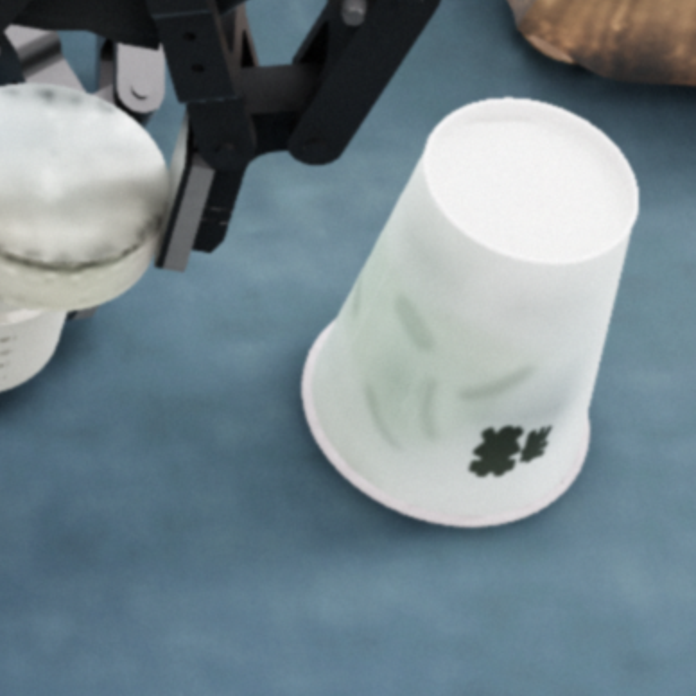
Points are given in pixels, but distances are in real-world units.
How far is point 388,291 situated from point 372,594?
73mm

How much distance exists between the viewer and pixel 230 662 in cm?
73.5

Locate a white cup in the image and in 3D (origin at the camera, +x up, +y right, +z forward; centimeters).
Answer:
(499, 374), at (-0.6, 3.5, 74.1)

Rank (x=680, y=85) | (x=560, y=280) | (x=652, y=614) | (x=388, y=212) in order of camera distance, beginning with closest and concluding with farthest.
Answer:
(x=560, y=280)
(x=652, y=614)
(x=388, y=212)
(x=680, y=85)

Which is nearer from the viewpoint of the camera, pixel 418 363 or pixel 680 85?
pixel 418 363

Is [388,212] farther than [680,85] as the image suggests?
No

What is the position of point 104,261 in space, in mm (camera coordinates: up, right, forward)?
(19, -53, 682)

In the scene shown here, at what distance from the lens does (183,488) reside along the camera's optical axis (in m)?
0.764

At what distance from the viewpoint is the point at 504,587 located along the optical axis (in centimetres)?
76.6

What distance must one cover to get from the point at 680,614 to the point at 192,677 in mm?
124

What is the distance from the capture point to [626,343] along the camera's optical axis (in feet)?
2.706

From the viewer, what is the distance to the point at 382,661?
745mm

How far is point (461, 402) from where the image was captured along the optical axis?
0.748 metres

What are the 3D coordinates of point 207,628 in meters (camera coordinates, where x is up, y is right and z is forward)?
(-0.066, -0.033, 0.740)

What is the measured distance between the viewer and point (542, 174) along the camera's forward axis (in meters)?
0.742

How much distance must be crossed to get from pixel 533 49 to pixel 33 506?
222mm

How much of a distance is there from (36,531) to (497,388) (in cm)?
11.4

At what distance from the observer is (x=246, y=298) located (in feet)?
2.648
